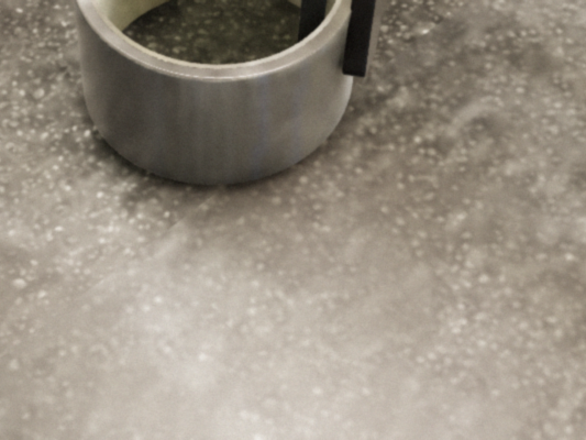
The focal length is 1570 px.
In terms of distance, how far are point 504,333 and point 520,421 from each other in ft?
0.089

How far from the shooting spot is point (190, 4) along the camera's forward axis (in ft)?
1.645

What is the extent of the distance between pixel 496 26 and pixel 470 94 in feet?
0.094

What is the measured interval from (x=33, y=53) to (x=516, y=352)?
7.02 inches

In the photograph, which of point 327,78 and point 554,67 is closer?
point 327,78

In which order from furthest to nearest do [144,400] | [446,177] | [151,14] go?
1. [151,14]
2. [446,177]
3. [144,400]

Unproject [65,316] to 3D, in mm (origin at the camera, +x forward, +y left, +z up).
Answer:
(437, 63, -27)

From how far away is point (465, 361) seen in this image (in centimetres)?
42.6

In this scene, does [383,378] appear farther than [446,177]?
No

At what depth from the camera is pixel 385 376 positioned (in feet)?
1.392

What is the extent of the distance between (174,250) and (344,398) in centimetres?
6.8

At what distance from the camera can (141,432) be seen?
0.416m

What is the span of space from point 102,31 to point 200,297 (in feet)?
0.257

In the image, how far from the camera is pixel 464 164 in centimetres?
46.4

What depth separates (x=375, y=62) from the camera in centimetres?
48.7

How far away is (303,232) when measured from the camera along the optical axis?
451 mm

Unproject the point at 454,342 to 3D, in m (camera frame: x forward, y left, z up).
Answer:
(0.430, -0.044, -0.034)

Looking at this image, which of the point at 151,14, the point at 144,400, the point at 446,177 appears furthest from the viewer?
the point at 151,14

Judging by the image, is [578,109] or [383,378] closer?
[383,378]

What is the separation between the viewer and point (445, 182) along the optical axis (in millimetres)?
460

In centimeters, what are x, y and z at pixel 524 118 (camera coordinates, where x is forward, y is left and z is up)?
(47.3, -7.0, 3.1)

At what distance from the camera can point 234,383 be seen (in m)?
0.424

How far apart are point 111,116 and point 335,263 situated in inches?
3.03
